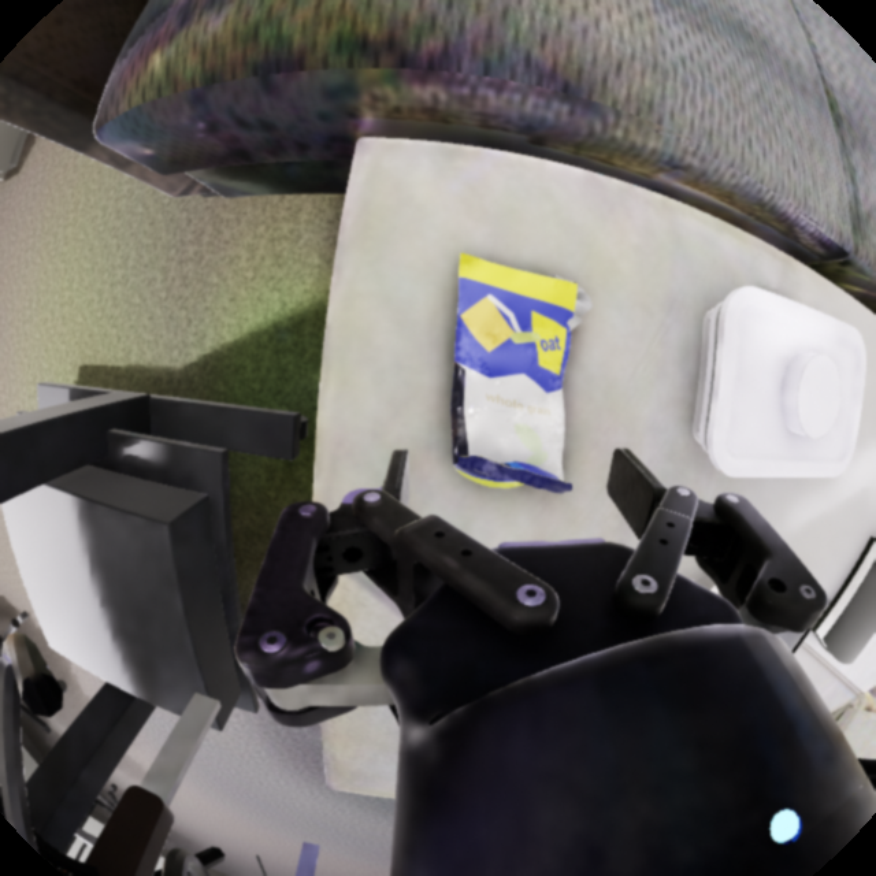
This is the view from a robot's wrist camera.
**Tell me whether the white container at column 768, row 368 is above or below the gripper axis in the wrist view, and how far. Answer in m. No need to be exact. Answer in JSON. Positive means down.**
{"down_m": -0.05}

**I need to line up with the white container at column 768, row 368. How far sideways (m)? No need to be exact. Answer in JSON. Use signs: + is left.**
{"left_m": -0.15}

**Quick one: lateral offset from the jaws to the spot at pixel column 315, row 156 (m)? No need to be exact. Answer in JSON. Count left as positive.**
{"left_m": 0.16}

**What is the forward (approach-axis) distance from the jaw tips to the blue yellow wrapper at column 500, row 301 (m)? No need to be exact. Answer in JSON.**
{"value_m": 0.04}

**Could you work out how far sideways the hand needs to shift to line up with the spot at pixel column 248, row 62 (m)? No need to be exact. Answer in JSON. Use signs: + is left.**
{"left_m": 0.18}

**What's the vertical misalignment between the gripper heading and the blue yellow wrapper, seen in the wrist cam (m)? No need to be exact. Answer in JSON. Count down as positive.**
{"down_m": -0.06}

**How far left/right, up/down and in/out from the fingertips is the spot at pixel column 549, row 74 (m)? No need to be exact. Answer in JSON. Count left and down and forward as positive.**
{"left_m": -0.05, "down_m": -0.24, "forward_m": 0.12}

